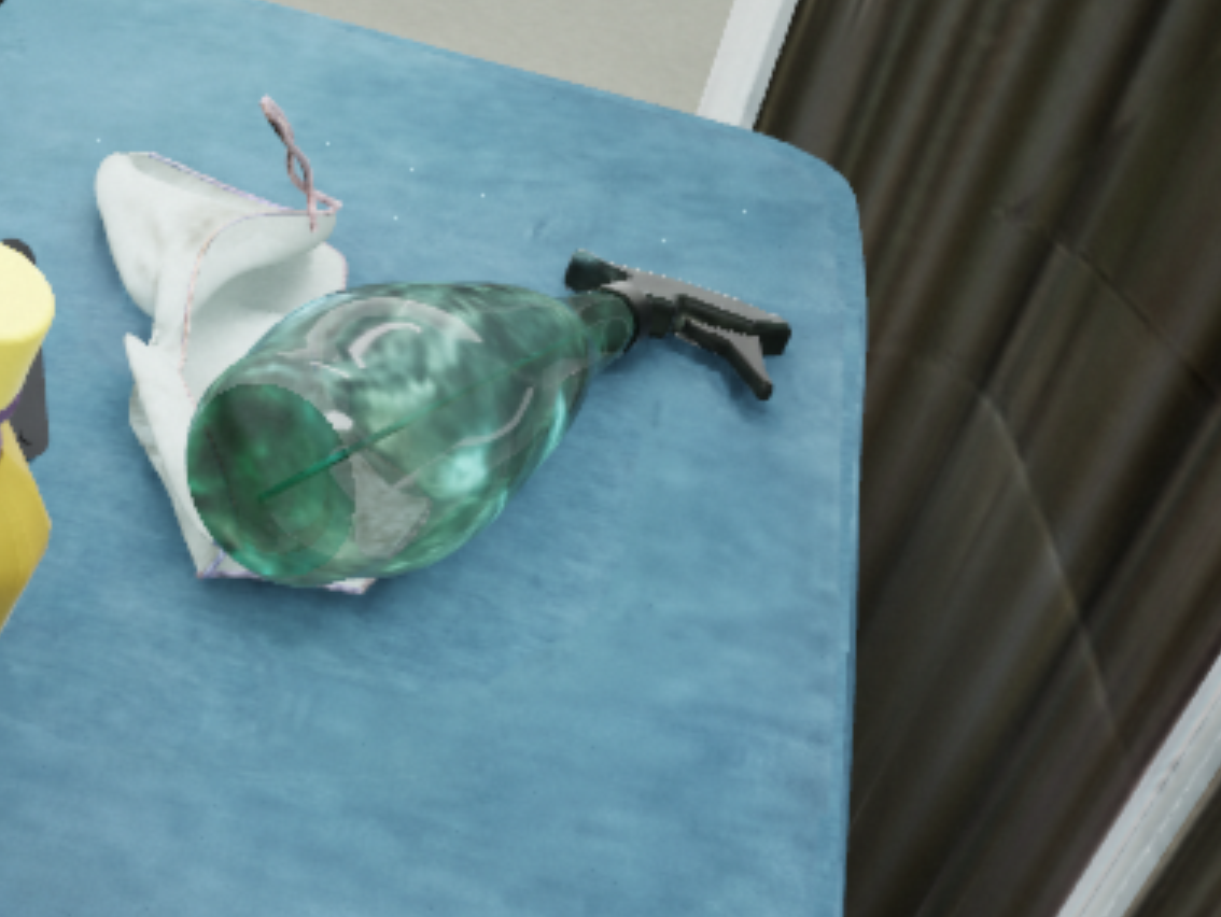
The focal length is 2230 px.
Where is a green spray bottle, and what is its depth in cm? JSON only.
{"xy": [460, 398], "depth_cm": 70.4}
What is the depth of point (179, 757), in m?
0.68
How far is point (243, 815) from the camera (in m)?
0.66
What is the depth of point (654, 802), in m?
0.70
